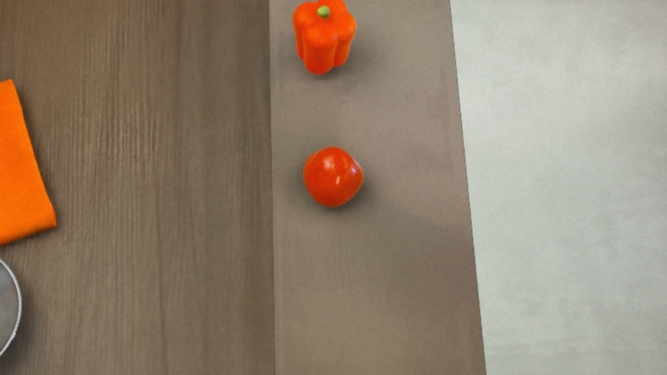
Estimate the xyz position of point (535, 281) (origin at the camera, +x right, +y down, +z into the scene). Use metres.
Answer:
(0.274, 0.128, 2.046)

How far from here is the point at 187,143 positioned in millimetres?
1342

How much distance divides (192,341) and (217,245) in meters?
0.093

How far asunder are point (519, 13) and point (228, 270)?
44.01 inches

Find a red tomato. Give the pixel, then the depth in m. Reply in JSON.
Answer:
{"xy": [324, 181], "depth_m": 1.129}

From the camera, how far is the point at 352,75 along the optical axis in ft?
4.000

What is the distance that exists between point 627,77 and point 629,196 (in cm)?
20.2

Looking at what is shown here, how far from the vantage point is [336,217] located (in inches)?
45.22

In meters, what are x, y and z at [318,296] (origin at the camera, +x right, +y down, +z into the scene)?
(-0.011, 0.080, 1.113)

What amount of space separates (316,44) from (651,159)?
1079 mm

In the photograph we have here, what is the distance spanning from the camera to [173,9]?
1422mm

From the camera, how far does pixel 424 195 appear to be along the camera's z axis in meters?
1.161

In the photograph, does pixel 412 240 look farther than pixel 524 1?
No

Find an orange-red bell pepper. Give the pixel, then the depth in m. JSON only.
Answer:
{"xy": [316, 22], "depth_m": 1.174}

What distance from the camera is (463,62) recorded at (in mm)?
2228

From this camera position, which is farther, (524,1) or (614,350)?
(524,1)

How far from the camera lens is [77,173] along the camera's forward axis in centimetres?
132.7

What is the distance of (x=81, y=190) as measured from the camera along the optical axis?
4.322 feet

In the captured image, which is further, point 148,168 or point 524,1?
point 524,1
